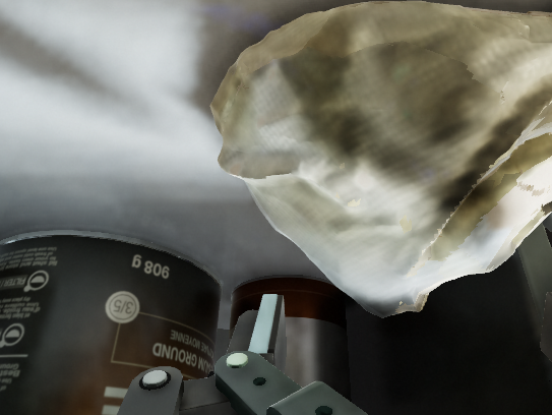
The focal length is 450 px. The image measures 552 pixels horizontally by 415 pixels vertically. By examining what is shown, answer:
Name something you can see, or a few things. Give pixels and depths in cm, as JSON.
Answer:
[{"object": "crumpled bag", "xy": [407, 195], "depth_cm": 13.2}]

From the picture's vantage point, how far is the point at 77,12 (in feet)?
0.468

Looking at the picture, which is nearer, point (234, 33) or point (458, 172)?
point (458, 172)

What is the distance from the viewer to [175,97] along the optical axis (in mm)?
172

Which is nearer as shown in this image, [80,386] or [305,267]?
[80,386]

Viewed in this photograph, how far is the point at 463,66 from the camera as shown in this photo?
0.373 ft

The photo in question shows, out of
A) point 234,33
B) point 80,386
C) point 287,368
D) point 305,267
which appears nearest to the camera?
point 234,33

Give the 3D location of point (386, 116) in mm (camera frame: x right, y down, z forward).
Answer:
(30, -25, 120)

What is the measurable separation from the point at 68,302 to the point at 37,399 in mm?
47

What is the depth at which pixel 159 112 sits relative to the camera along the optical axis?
179 mm

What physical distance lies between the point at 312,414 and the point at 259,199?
9.3cm

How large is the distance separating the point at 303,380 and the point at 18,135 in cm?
20.0

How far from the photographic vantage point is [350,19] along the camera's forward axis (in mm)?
119

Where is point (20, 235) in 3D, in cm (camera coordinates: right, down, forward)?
(-14.7, 1.6, 26.6)

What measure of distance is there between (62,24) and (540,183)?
0.162m

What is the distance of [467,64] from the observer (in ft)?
0.373

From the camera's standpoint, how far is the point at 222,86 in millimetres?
147

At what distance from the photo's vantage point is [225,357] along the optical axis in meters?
0.110
